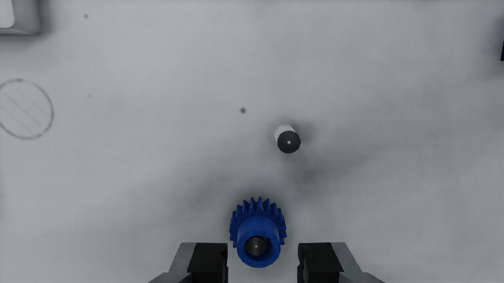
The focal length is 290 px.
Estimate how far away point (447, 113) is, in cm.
11.3
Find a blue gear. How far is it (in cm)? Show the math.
Pixel: (245, 222)
Opposite edges: (257, 199), (257, 267)
Apparent span = 267 - 199 = 68 px
Real span ≈ 2.6 cm
Distance = focal length × real span / apparent span = 290 × 2.6 / 68 = 11.1 cm
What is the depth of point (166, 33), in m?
0.107
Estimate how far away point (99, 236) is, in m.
0.124
